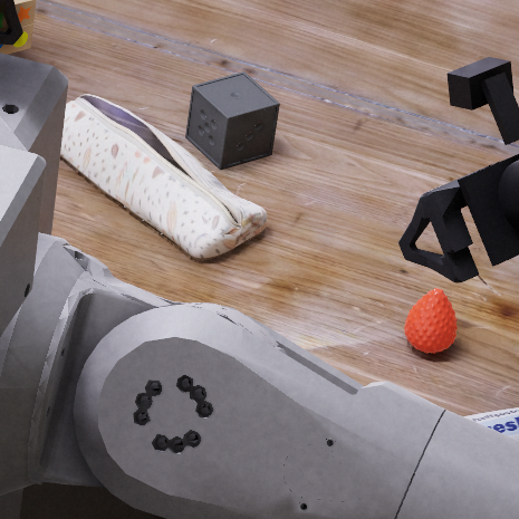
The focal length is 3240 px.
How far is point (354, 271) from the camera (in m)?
2.611
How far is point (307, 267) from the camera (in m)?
2.606
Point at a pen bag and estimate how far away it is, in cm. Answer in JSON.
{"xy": [171, 201], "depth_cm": 260.6}
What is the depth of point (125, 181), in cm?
262.9
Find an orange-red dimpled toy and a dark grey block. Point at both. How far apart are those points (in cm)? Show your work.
Orange-red dimpled toy: at (434, 318), depth ≈ 251.3 cm
Dark grey block: at (242, 108), depth ≈ 268.9 cm
Offset across the image ≈ 22.7 cm
Depth offset = 268.9 − 251.3 = 17.6 cm
Straight-line distance = √(offset across the image² + depth offset²) = √(22.7² + 17.6²) = 28.7 cm
